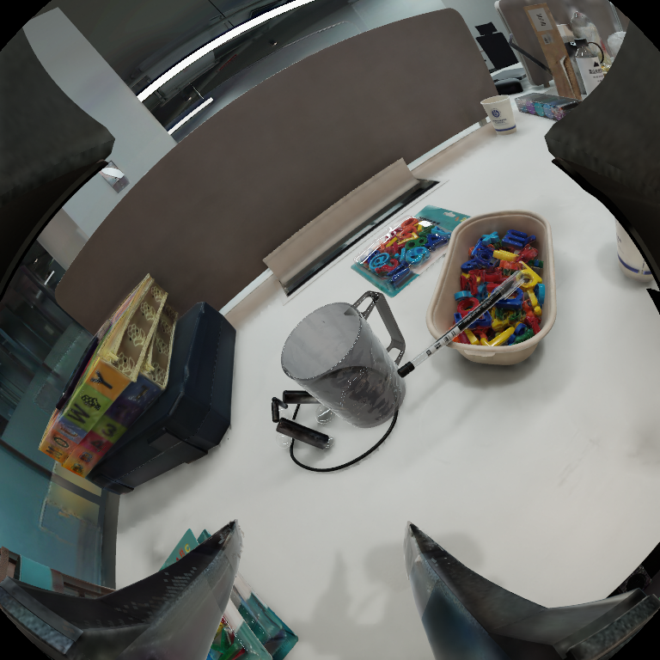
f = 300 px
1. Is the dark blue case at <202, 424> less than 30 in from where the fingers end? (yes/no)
Yes
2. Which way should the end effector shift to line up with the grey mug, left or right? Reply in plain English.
I'm going with right.
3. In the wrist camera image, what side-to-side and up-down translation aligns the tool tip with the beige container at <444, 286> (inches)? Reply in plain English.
That's 4.4 in to the right and 3.8 in up.
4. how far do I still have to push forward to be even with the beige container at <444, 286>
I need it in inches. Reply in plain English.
Estimated 7.3 in.
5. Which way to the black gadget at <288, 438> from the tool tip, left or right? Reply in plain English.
The answer is left.
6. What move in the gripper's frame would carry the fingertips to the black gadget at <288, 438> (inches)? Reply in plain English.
The fingertips will meet the black gadget at <288, 438> after a gripper-frame move of 1.6 in to the left, 2.3 in down and 7.8 in forward.
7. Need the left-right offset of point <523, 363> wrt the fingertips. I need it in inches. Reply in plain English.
That's 6.6 in to the right.
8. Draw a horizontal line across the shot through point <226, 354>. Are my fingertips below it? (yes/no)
Yes.
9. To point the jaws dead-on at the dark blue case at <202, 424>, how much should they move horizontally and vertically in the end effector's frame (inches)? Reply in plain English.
The in-plane displacement from the gripper axis to the dark blue case at <202, 424> amounts to 6.3 in to the left and 2.9 in down.
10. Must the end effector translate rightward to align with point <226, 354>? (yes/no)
No
